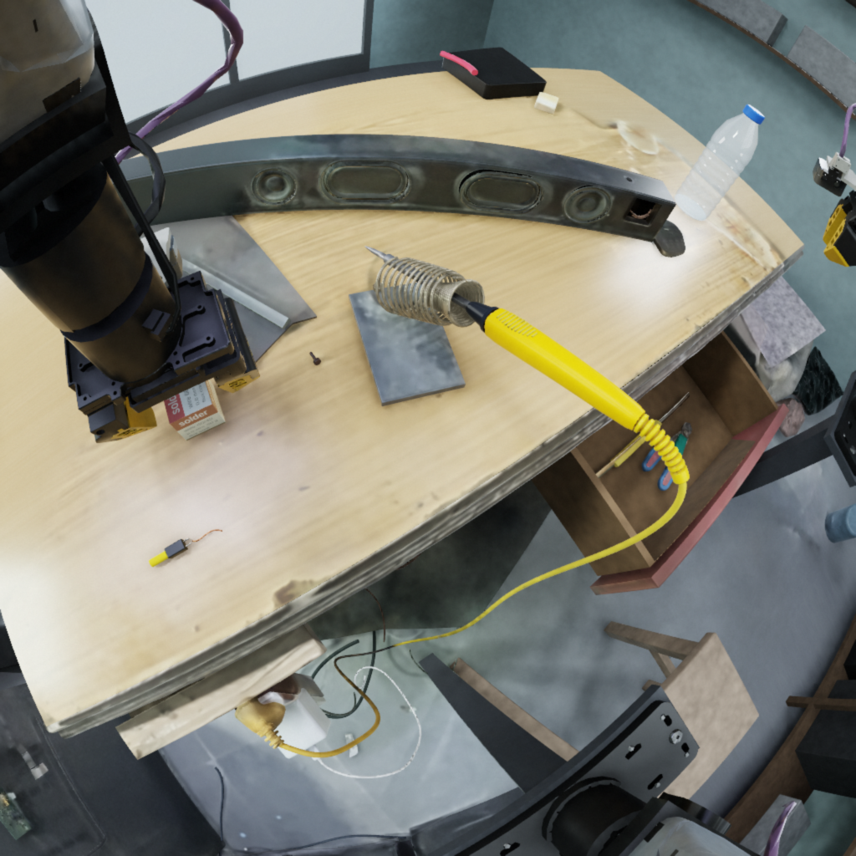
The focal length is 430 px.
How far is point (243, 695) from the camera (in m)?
0.277
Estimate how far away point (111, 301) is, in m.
0.141
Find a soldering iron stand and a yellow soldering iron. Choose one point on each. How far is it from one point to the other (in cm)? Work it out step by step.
Soldering iron stand: at (402, 341), depth ≈ 34.4 cm
Yellow soldering iron: at (605, 393), depth ≈ 21.5 cm
Offset across the image ≈ 12.5 cm
Depth offset = 34.4 - 21.5 = 12.9 cm
Straight-line distance = √(offset across the image² + depth offset²) = √(12.5² + 12.9²) = 18.0 cm
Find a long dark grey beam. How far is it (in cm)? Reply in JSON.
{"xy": [535, 185], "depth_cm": 38.9}
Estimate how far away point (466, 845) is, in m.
0.194
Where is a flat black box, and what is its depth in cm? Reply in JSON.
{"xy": [474, 68], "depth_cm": 53.1}
